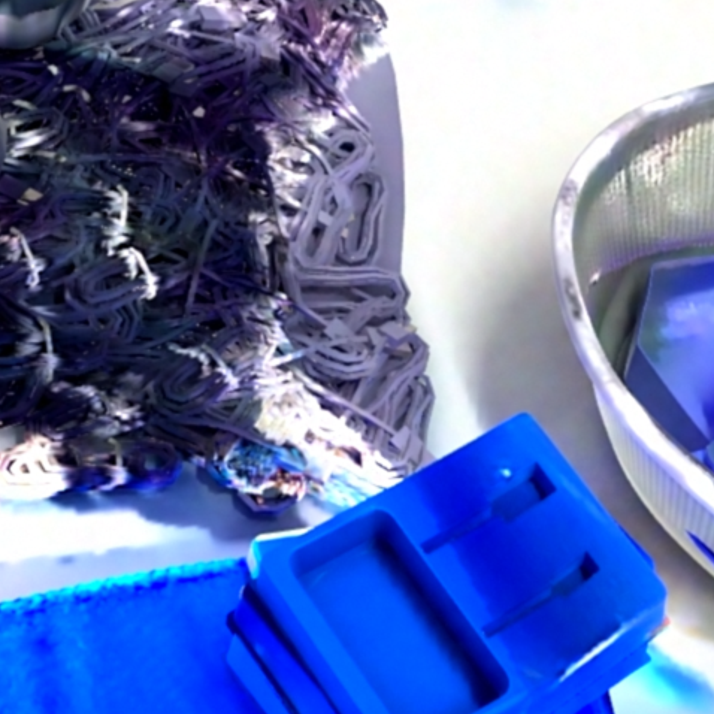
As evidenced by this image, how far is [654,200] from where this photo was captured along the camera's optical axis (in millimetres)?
928

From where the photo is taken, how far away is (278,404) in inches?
34.57

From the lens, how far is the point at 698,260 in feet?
3.06

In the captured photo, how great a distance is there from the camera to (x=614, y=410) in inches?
30.42

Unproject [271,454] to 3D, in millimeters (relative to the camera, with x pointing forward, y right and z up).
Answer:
(847, -43, -50)

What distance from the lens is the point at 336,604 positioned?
0.62 m

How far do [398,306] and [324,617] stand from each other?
32.4cm

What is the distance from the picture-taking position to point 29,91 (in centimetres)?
95.2

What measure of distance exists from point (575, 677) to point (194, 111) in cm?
45.2

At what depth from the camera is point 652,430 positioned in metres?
0.76

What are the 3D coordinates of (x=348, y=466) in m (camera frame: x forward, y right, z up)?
(0.851, -0.004, -0.056)

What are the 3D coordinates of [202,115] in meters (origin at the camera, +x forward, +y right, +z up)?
(0.940, -0.086, 0.134)

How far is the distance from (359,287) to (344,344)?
0.06 meters

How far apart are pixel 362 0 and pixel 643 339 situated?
297 millimetres

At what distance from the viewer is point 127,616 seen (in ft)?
2.25

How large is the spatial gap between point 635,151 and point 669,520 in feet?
0.66

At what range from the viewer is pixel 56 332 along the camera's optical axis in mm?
867
